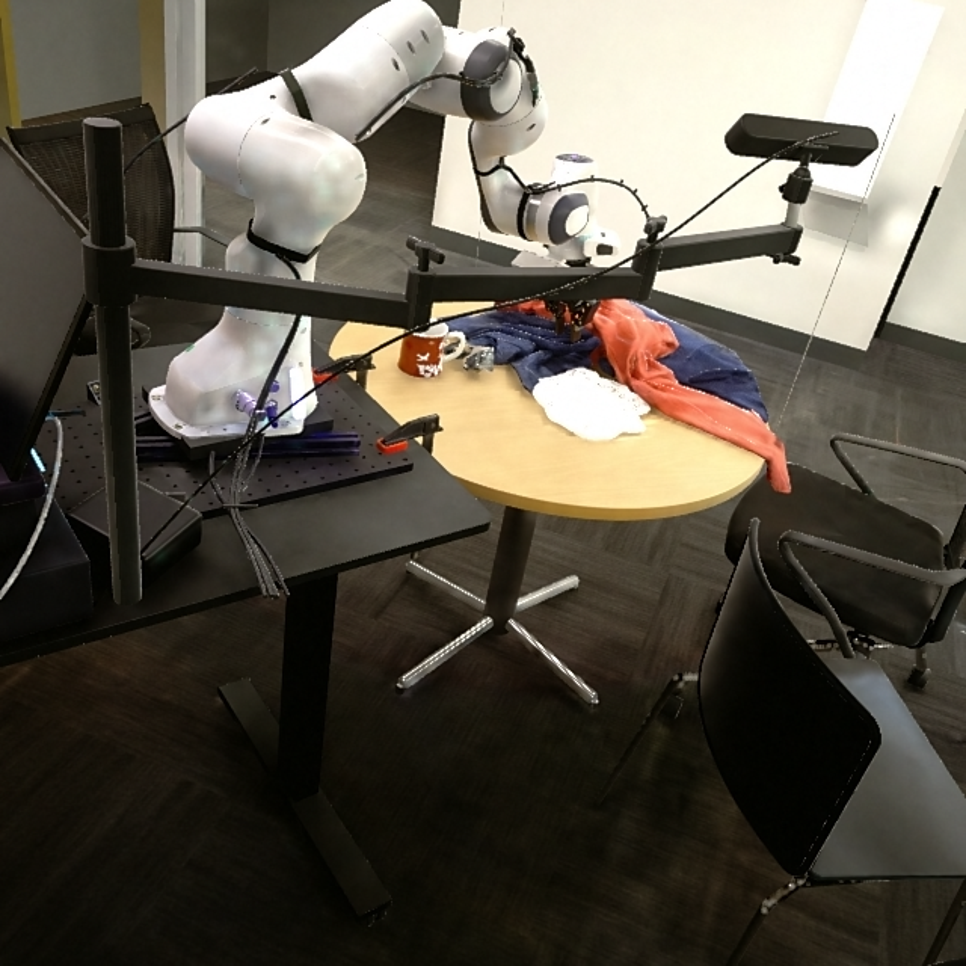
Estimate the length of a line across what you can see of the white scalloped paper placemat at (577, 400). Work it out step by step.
Physical span ≈ 22.7 cm
Edges: (537, 383), (644, 429)
Apparent span = √((644 − 537)² + (429 − 383)²) = 116 px
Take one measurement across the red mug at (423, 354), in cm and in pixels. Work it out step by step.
Physical span ≈ 14.4 cm
Edges: (397, 365), (464, 339)
Apparent span = √((464 − 397)² + (365 − 339)²) = 72 px
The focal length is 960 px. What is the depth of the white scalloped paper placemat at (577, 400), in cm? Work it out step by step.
Depth = focal length × physical span ÷ apparent span = 960 × 22.7 ÷ 116 = 187.9 cm
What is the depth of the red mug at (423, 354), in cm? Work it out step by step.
Depth = focal length × physical span ÷ apparent span = 960 × 14.4 ÷ 72 = 192.0 cm
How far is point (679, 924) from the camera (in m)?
1.787
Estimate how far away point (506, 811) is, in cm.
193.9
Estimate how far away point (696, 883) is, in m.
1.866
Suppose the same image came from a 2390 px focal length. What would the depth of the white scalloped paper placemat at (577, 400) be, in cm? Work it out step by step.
Depth = focal length × physical span ÷ apparent span = 2390 × 22.7 ÷ 116 = 467.7 cm
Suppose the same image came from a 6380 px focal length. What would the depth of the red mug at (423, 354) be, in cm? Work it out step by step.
Depth = focal length × physical span ÷ apparent span = 6380 × 14.4 ÷ 72 = 1276.0 cm
